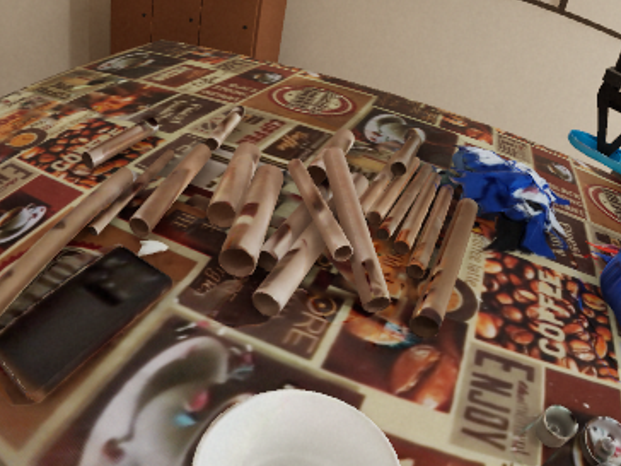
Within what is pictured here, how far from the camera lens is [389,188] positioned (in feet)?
1.825

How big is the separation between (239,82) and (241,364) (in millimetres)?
682

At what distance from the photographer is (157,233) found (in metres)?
0.458

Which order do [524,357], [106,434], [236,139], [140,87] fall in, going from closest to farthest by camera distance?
[106,434] < [524,357] < [236,139] < [140,87]

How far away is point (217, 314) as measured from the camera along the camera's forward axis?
0.379 m

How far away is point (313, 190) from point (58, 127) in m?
0.470

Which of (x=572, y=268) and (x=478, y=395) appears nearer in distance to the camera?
(x=478, y=395)

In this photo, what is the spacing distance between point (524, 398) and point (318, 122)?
567 mm

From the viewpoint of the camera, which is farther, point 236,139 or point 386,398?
point 236,139

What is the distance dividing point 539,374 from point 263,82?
0.767 meters

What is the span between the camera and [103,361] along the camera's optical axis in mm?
322

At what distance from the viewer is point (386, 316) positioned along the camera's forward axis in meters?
0.401

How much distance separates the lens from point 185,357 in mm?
338

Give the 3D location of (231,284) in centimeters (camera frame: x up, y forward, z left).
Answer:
(-4.8, 41.2, 7.6)

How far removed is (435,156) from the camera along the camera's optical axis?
2.319 feet

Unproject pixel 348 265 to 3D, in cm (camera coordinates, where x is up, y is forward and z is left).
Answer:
(-3.4, 45.5, -4.0)

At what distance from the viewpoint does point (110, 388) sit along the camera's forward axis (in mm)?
303
